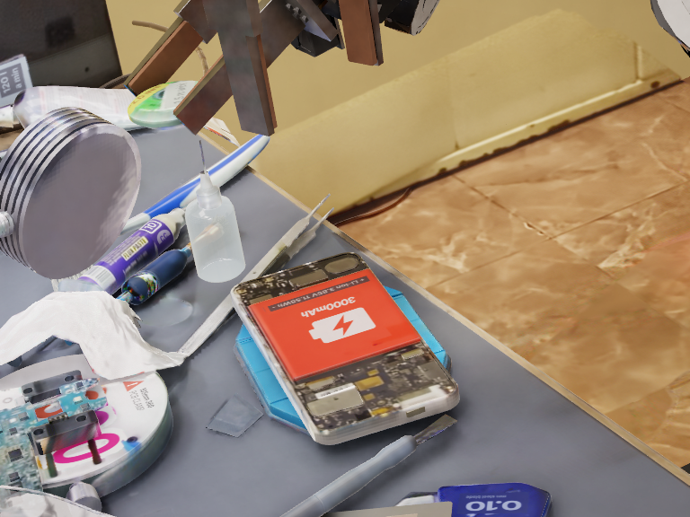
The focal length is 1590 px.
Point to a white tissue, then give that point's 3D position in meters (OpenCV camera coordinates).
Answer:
(92, 328), at (-0.124, 0.034, 0.777)

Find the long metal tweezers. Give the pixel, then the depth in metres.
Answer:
[280, 248], 0.884 metres

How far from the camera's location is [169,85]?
83.8 cm

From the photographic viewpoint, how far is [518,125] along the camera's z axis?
2571 mm

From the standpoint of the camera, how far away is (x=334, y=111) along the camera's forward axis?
7.836 ft

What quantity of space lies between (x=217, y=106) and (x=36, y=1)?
0.336m

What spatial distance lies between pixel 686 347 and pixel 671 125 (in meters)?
0.642

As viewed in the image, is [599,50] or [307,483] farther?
[599,50]

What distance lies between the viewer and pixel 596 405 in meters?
1.945

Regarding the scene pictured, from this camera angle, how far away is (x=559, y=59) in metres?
2.560

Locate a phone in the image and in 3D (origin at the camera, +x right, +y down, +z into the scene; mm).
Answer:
[347, 372], at (1, 54, 755)

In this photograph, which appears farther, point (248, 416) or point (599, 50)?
point (599, 50)

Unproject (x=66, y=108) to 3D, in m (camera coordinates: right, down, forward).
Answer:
(-0.106, -0.058, 0.608)

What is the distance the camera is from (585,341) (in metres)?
2.067

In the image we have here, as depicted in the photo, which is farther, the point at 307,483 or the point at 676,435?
the point at 676,435

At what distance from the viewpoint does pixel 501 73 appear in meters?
2.514

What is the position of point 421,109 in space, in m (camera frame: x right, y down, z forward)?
(0.119, -0.231, 2.466)

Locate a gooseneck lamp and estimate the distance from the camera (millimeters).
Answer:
(77, 218), 612 millimeters

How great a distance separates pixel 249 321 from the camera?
2.647 feet

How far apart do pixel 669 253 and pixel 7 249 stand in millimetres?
1723

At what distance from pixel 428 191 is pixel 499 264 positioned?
0.265 meters
